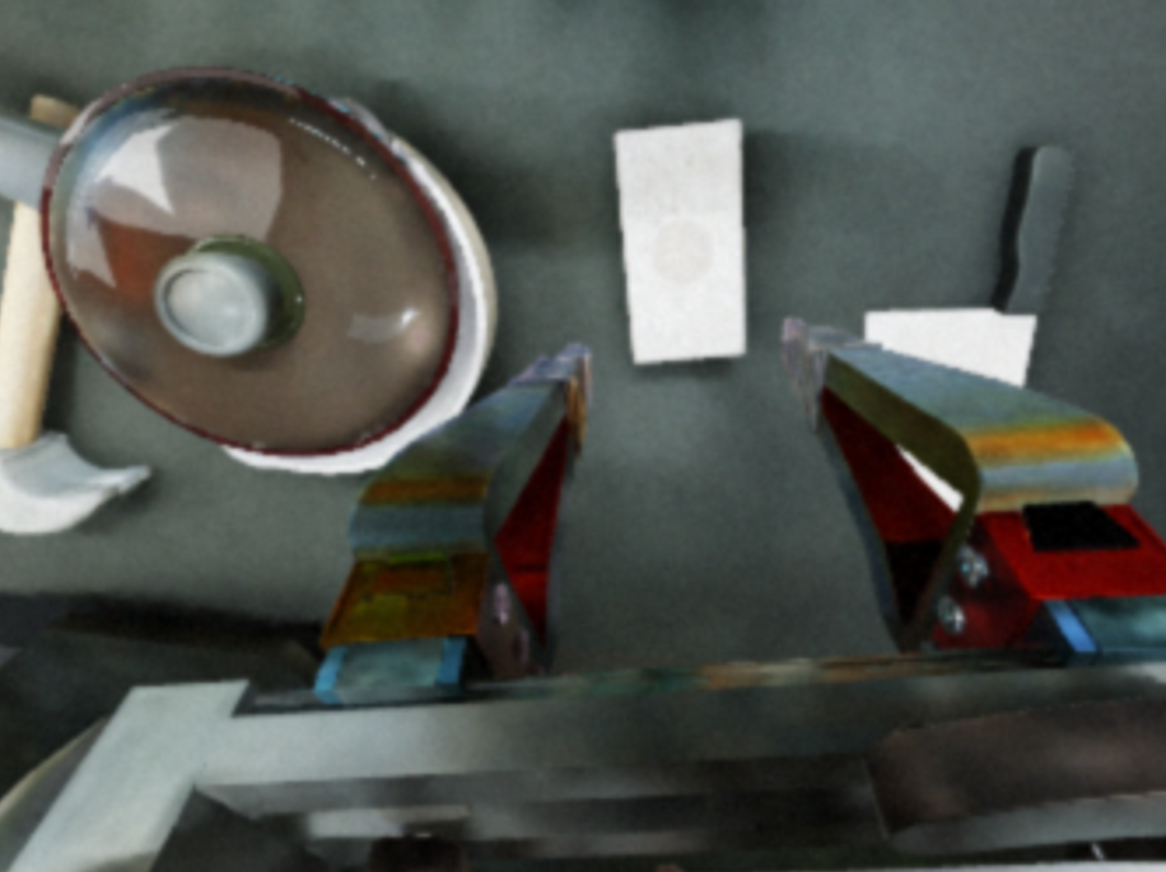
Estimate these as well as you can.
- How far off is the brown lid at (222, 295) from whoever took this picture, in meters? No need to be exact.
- About 0.14 m
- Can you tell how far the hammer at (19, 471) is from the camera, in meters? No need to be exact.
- About 0.20 m
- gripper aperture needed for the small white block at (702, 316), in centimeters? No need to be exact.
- About 4 cm
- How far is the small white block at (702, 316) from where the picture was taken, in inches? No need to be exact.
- About 7 in
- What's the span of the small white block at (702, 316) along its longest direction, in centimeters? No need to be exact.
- About 7 cm
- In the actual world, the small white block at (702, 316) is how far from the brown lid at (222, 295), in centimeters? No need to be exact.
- About 13 cm
